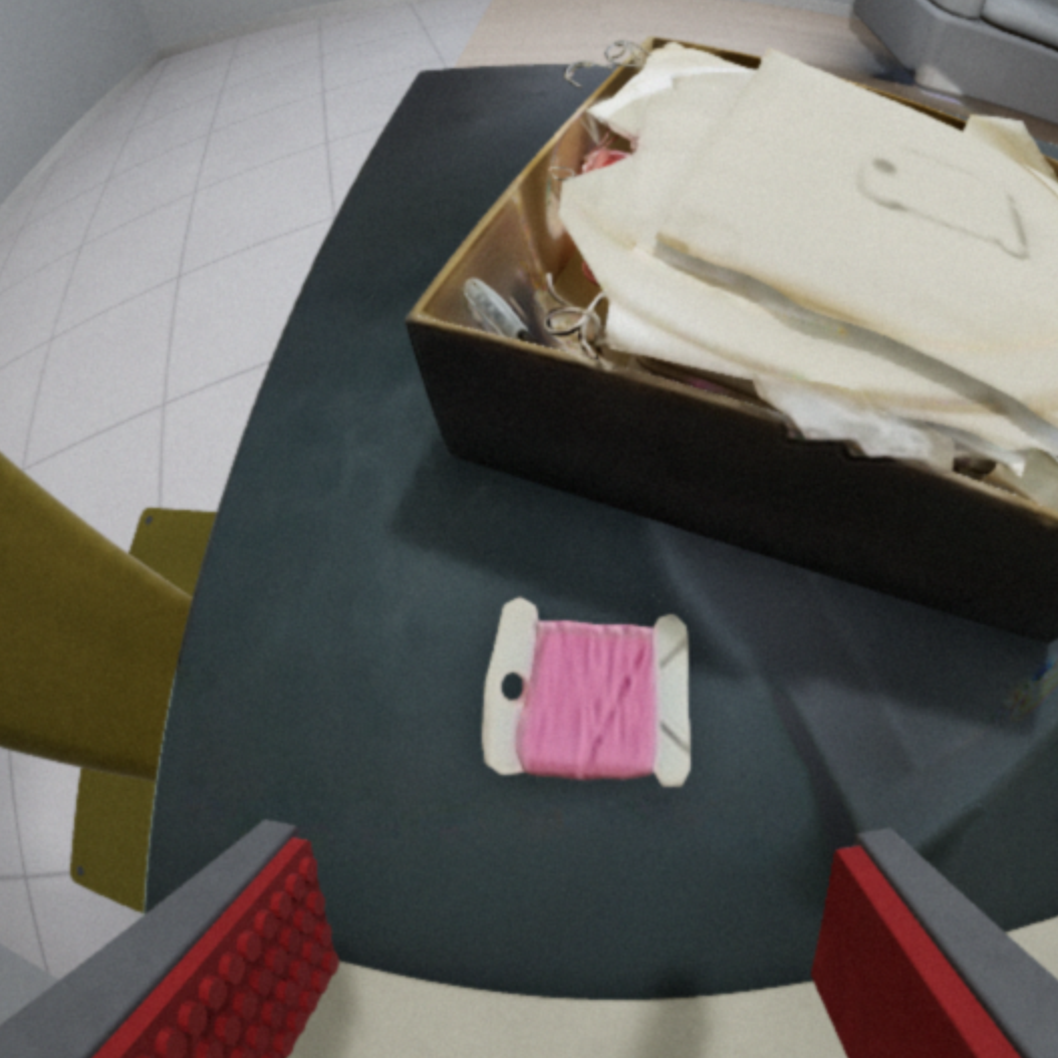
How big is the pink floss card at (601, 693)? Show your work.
Actual size ≈ 4.2 cm
Edges: (486, 684), (688, 700)
Size in the image = √((688 - 486)² + (700 - 684)²) = 203 px
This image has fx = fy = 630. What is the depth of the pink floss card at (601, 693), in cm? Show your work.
Distance from the camera = focal length × actual size / size in the image = 630 × 4.2 / 203 = 13.0 cm
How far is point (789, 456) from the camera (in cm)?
10.8
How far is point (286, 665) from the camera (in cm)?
12.7
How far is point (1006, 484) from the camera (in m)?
0.148
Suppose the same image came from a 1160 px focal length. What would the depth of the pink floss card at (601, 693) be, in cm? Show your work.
Distance from the camera = focal length × actual size / size in the image = 1160 × 4.2 / 203 = 24.0 cm
